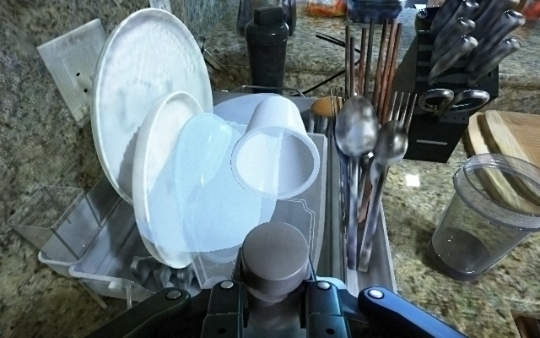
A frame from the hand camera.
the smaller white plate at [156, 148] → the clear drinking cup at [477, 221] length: 14 inches
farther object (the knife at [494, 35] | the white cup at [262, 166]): The knife
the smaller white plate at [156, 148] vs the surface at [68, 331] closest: The smaller white plate at [156, 148]
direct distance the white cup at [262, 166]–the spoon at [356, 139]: 4 inches
